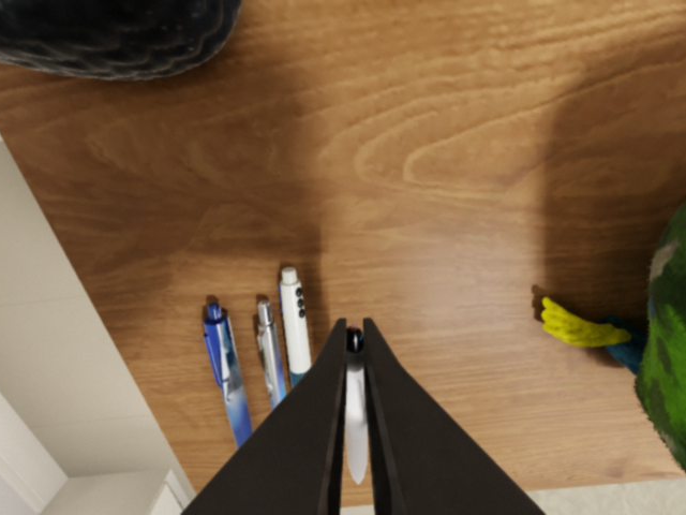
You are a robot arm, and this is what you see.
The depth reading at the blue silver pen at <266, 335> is 150 mm.
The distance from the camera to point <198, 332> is 160 mm.
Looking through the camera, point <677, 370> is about 103 mm away.
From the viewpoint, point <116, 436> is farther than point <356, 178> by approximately 1268 mm.
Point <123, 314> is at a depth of 156 mm.
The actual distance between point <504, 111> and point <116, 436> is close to 1939 mm.
